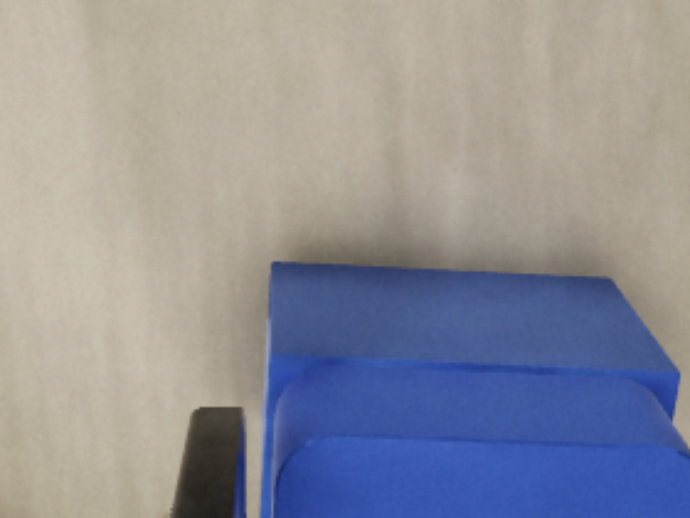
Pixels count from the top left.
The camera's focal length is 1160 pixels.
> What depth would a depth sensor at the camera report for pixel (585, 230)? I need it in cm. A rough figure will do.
It's about 21 cm away.
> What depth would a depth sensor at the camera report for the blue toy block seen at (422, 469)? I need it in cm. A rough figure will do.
It's about 16 cm away.
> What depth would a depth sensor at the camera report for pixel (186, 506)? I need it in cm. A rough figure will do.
It's about 13 cm away.
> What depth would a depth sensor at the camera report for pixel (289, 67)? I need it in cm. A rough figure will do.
It's about 20 cm away.
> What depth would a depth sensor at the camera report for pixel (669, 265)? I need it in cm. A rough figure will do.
It's about 21 cm away.
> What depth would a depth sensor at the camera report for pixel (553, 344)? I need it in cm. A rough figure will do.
It's about 18 cm away.
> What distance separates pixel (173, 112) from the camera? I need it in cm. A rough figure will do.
Close to 20 cm.
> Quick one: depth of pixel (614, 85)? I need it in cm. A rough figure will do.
Pixel (614, 85) sits about 20 cm away.
